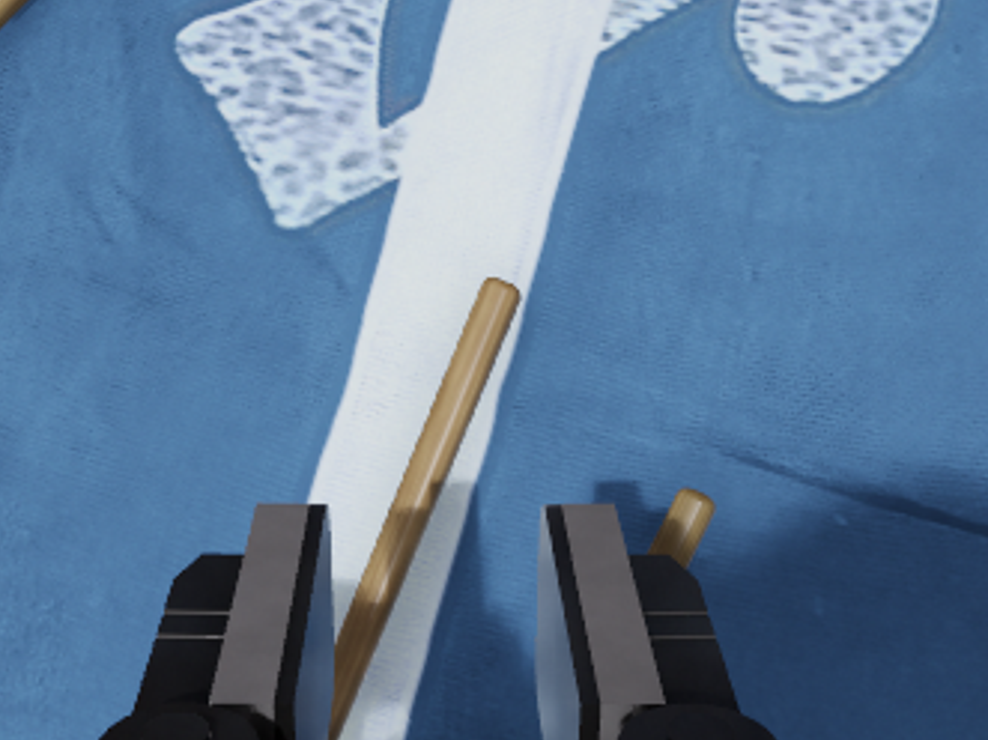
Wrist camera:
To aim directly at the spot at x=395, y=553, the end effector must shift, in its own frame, down.
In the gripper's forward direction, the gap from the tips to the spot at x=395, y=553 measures 13.0 cm.
